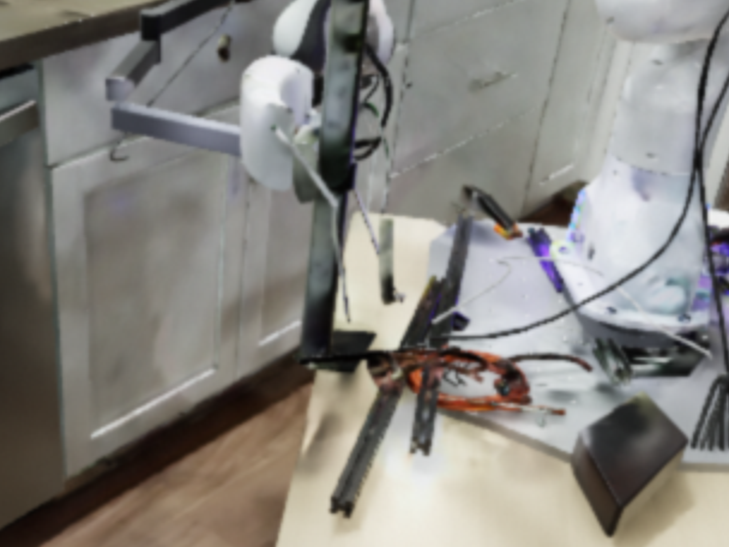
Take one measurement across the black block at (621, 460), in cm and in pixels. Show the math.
Actual size ≈ 8.3 cm
Edge pixels: (587, 426), (654, 492)
Size in the image = √((654 − 587)² + (492 − 426)²) = 94 px
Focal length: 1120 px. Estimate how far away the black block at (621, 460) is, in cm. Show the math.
Distance from the camera = focal length × actual size / size in the image = 1120 × 8.3 / 94 = 98.9 cm
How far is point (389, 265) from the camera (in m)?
1.106
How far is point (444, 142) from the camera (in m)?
2.386
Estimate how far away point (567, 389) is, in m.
1.183
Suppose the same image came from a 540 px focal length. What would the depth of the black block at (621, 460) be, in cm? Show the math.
Distance from the camera = focal length × actual size / size in the image = 540 × 8.3 / 94 = 47.7 cm
